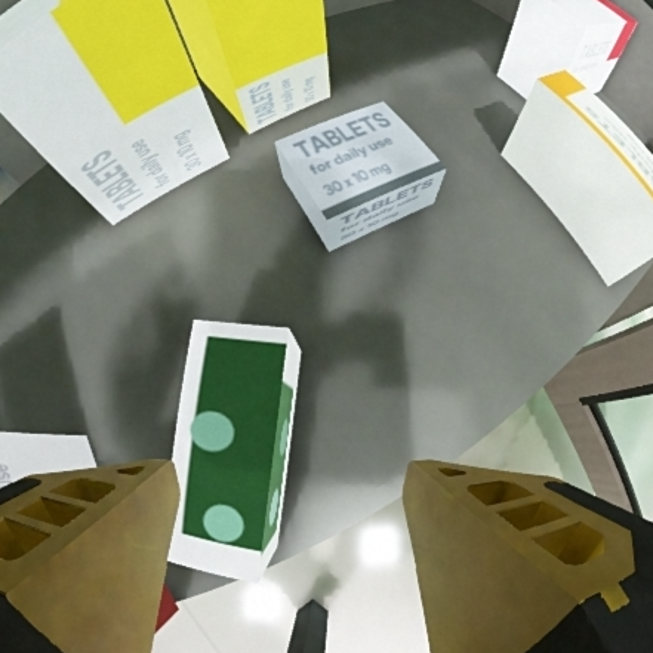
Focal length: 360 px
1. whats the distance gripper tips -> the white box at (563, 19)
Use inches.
11.2 in
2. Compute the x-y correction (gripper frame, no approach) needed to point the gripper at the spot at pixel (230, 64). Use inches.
left by 1.3 in and up by 5.7 in
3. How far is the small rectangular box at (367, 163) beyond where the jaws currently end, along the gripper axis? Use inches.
4.1 in
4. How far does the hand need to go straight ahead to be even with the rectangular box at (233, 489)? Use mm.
21 mm
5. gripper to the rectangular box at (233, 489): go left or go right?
left
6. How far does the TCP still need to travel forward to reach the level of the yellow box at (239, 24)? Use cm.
10.7 cm
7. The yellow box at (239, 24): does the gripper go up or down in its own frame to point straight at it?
up
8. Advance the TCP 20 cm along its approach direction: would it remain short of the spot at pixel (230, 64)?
no
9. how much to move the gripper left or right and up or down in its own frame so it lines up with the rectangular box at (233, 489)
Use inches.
left by 0.8 in and down by 1.0 in
